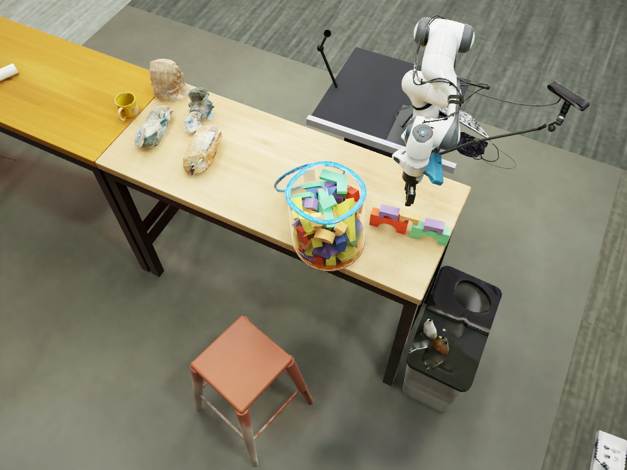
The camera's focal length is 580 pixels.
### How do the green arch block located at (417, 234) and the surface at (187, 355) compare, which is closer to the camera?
green arch block located at (417, 234)

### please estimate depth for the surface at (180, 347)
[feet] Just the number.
10.2

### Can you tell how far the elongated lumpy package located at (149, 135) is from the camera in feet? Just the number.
8.2

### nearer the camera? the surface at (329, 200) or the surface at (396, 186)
surface at (329, 200)

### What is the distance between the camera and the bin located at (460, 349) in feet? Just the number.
8.3

